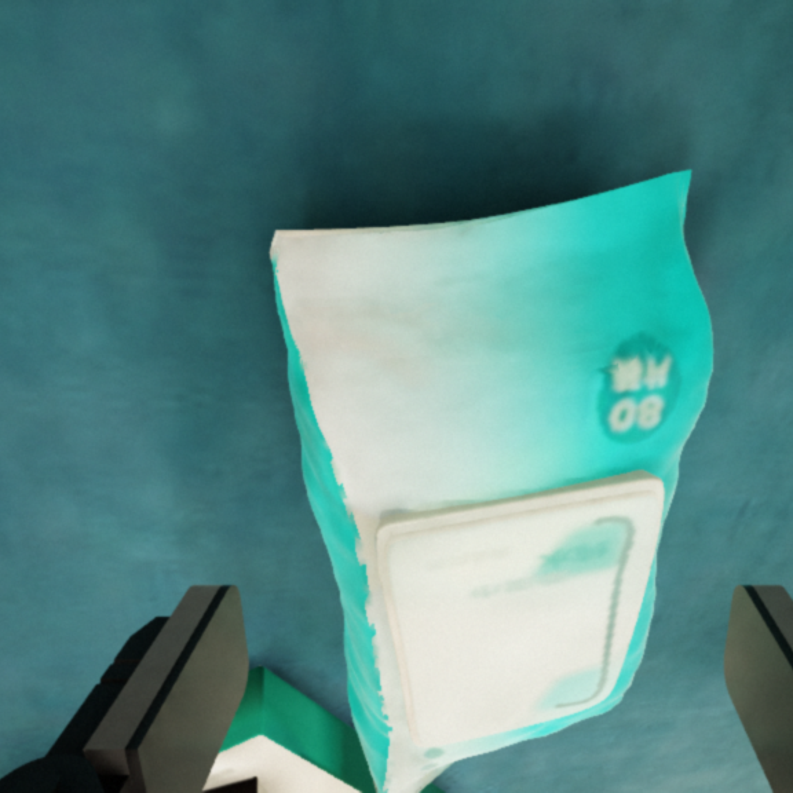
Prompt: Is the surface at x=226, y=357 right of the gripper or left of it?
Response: left

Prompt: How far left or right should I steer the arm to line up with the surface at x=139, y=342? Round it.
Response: left by 3 inches

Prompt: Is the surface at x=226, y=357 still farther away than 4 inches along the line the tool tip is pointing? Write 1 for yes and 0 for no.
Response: 0

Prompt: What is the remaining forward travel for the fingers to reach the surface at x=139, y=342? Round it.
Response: 2 inches

